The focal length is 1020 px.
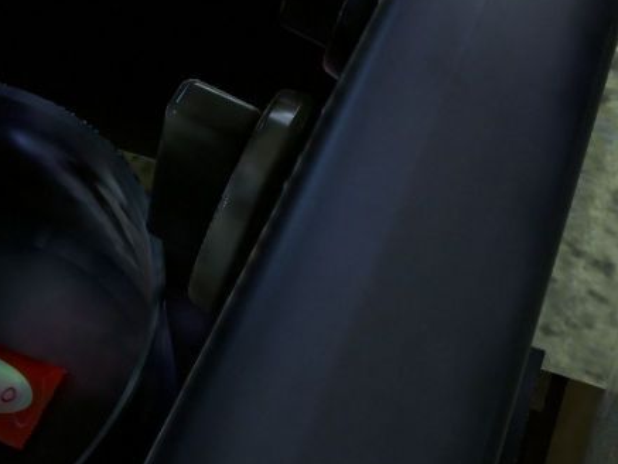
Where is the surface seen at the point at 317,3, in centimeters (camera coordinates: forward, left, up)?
(24.5, -0.2, 5.5)

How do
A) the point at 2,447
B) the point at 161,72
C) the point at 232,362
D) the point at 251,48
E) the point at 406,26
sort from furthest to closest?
the point at 161,72 > the point at 251,48 > the point at 2,447 > the point at 406,26 > the point at 232,362

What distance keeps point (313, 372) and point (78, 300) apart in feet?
1.122

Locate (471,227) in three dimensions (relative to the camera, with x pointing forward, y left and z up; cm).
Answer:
(10.8, -1.7, 0.1)

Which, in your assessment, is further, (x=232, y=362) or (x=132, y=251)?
(x=132, y=251)

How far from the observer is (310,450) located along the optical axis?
9.2 centimetres

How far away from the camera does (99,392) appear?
39.9 cm

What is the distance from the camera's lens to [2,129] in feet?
1.303

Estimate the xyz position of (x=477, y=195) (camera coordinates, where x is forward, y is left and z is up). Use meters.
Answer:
(0.110, -0.018, 0.004)

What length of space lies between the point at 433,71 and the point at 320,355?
0.042 meters

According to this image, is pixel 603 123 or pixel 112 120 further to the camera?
pixel 603 123

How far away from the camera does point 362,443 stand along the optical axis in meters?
0.093

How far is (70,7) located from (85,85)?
51mm

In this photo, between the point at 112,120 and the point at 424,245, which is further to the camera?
the point at 112,120

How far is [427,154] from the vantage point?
0.114m

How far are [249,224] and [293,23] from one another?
92mm

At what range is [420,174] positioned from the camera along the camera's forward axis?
112mm

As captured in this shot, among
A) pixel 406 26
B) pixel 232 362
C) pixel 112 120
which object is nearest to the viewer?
pixel 232 362

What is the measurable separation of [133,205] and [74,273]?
8.8cm

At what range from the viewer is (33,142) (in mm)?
396

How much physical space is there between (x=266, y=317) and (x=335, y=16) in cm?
15.6

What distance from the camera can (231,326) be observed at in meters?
0.103

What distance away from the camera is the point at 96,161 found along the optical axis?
0.374 m
